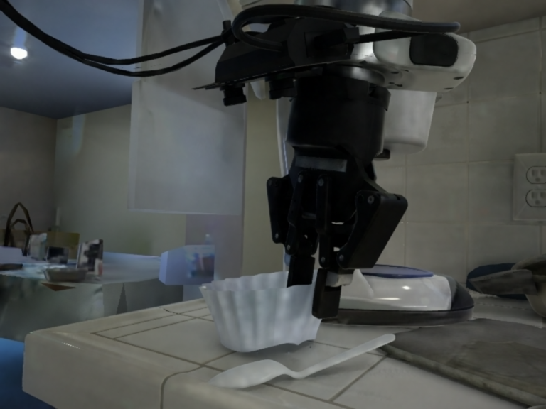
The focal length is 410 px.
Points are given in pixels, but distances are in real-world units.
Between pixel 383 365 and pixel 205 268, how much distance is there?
151.7cm

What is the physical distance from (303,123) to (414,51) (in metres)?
0.086

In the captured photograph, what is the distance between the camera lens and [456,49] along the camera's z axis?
26.3 cm

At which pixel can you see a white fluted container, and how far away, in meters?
[291, 320], 0.333 meters

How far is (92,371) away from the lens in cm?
32.1

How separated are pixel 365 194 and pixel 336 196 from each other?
30 mm

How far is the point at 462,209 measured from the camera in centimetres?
75.2

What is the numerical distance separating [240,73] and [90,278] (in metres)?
1.876

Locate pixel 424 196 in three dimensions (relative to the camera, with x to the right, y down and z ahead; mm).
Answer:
(293, -16, 790)

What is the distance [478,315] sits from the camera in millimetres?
521

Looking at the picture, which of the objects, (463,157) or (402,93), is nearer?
(402,93)

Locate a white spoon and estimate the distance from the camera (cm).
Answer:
(257, 377), 27.0 cm

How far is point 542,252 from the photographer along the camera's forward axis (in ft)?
2.234

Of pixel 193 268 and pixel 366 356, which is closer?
pixel 366 356

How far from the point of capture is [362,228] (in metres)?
0.266

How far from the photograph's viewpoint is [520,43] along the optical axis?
2.346 feet

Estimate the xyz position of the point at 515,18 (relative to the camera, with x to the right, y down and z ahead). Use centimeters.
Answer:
(42.4, -32.5, 71.1)

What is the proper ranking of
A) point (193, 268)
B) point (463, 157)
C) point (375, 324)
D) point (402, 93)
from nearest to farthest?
1. point (375, 324)
2. point (402, 93)
3. point (463, 157)
4. point (193, 268)

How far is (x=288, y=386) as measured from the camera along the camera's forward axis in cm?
27.6
